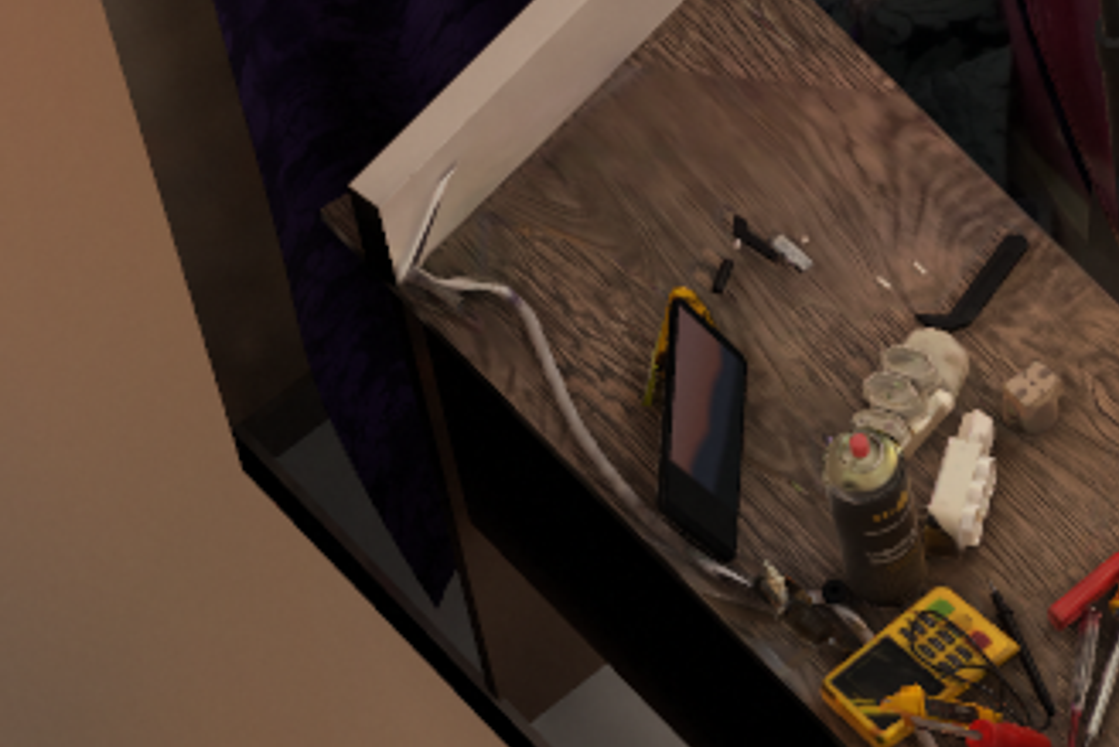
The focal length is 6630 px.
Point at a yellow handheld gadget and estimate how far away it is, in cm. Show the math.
Position in the image: (840, 690)
Endpoints: (850, 725), (982, 616)
Apparent size = sqrt((982 - 850)**2 + (725 - 616)**2) = 171 px
Actual size ~ 12.2 cm
Depth = focal length * actual size / apparent size = 6630 * 12.2 / 171 = 473.0 cm
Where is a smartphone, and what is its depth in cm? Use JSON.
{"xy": [711, 448], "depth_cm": 463.6}
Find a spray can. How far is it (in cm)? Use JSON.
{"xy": [885, 526], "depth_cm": 451.4}
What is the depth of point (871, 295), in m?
4.716
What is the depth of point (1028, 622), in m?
4.613
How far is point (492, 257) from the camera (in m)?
4.728
